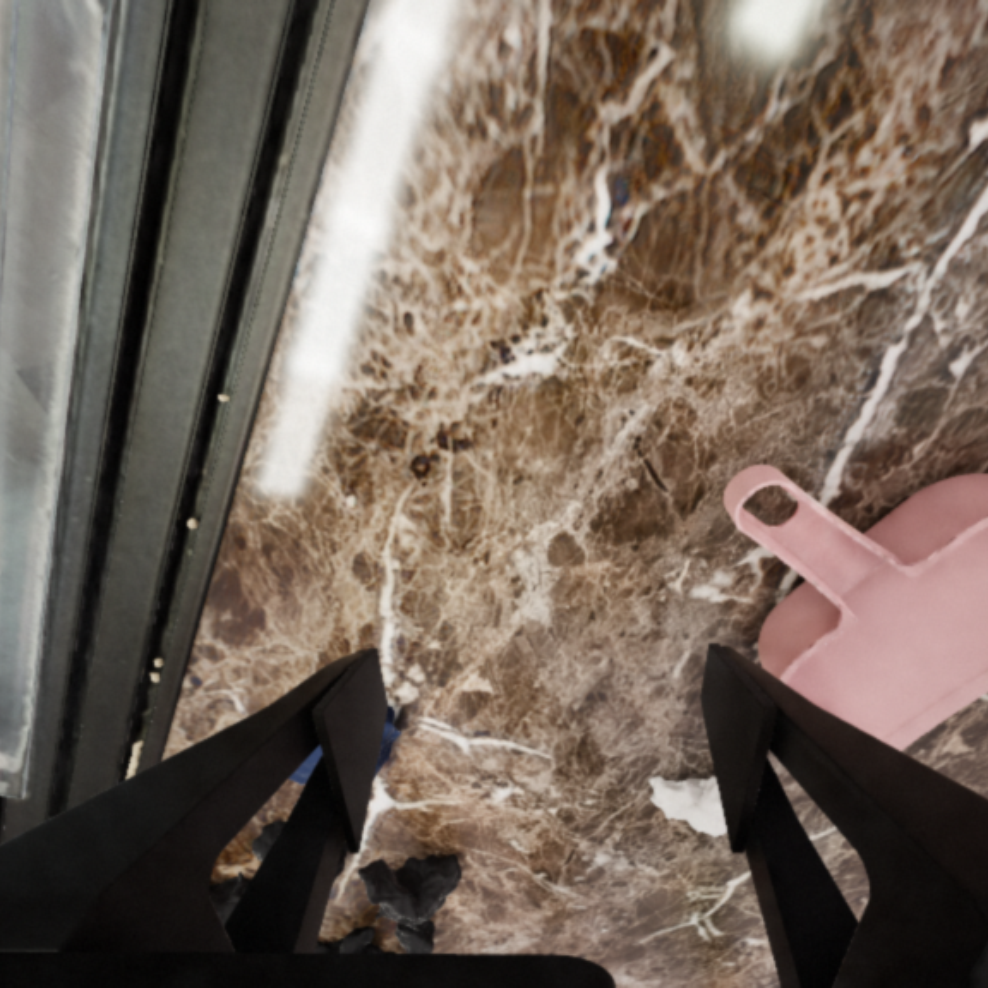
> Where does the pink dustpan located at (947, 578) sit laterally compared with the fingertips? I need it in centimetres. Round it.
17 to the right
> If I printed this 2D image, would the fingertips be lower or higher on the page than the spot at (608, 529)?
Lower.
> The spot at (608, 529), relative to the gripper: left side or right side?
right
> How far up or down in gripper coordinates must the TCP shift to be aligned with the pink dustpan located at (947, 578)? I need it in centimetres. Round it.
4 down
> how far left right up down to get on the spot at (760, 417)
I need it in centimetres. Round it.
8 to the right, then 3 up
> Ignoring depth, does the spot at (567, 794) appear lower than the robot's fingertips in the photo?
Yes.
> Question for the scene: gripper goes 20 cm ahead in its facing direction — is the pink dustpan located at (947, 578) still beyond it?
No.
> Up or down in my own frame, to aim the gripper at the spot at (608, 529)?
down
